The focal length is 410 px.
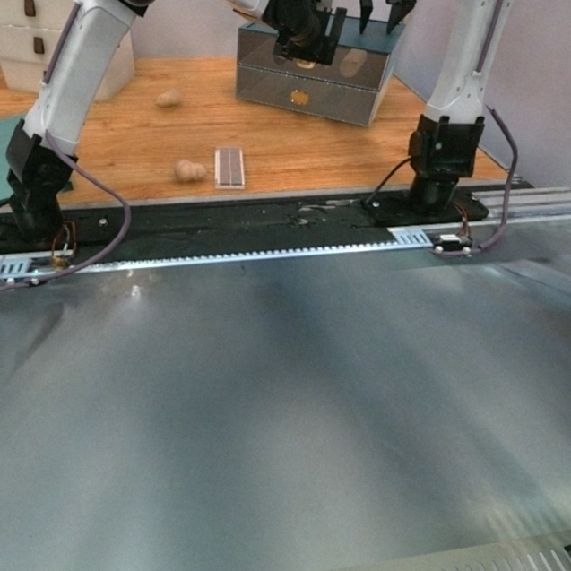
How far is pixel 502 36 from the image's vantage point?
909 mm

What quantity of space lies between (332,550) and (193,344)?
0.765 ft

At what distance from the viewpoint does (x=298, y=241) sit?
626 mm

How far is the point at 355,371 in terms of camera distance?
493 mm

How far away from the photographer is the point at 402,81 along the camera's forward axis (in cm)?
124.9

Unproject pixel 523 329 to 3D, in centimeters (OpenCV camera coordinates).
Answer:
(28.7, 4.7, 57.3)

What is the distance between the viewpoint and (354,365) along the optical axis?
49.8cm

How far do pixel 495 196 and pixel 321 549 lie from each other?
2.181ft

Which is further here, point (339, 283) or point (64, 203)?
point (64, 203)

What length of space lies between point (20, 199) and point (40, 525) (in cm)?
37.4

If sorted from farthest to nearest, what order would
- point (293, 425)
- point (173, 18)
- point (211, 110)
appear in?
1. point (173, 18)
2. point (211, 110)
3. point (293, 425)

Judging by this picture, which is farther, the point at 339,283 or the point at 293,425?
the point at 339,283

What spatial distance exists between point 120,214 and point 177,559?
1.529 feet

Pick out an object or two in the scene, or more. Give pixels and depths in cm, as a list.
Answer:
- brown eyeshadow palette (235, 176): 70.9 cm

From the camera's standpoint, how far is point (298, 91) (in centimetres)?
87.7

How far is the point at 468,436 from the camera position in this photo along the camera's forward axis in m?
0.464

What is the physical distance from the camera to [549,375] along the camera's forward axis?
20.94 inches

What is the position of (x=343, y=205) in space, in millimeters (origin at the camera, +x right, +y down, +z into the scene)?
(92, -142, 707)
